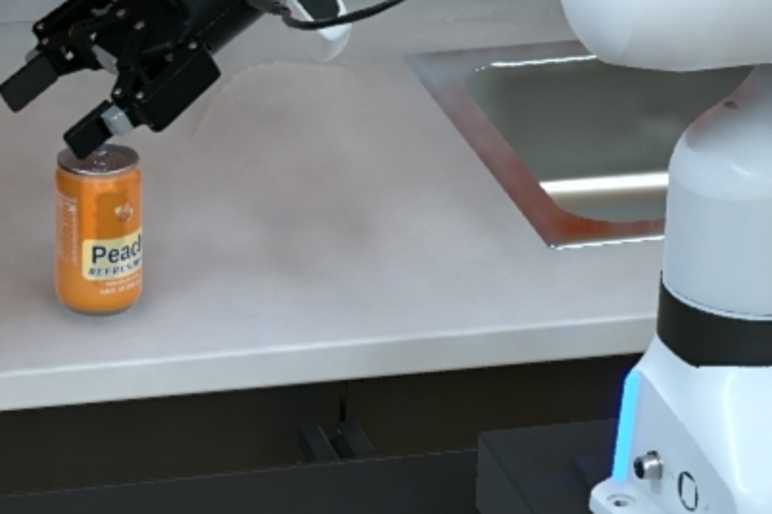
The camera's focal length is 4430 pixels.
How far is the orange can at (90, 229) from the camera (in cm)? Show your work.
Real size ~ 5.5 cm
Edge pixels: (56, 229), (141, 229)
Size in pixels = 141 - 56 = 85 px
Distance from the camera = focal length * real size / size in pixels = 4430 * 5.5 / 85 = 286.6 cm
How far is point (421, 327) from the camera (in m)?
2.84
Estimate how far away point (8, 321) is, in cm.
285.6
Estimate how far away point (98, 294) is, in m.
2.85
